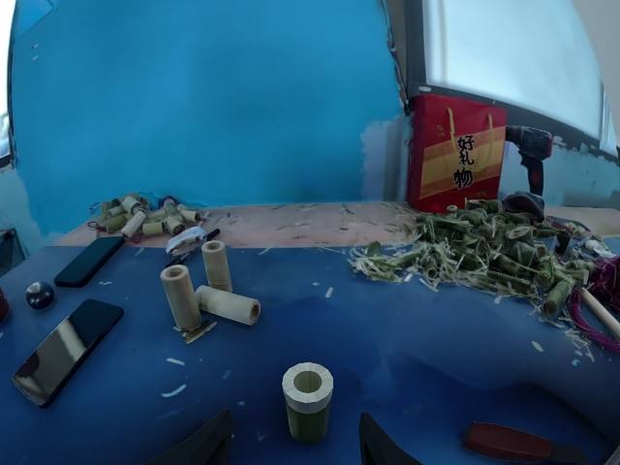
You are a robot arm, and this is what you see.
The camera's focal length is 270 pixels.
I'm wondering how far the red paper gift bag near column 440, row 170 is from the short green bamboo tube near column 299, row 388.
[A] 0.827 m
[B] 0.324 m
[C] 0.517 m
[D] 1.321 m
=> C
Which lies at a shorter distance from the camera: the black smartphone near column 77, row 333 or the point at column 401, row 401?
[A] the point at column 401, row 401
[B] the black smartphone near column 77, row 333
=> A
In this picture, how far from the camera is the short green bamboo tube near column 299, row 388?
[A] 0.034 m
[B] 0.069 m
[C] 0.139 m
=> C
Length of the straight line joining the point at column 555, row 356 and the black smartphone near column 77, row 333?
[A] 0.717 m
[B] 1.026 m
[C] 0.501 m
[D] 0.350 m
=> C
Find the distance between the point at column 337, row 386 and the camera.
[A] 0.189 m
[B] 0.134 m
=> A
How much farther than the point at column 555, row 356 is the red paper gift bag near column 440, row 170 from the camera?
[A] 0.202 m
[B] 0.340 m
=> B
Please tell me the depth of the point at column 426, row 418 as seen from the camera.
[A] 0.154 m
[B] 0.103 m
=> A
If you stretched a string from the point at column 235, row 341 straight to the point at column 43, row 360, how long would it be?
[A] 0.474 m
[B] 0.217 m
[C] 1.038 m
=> B
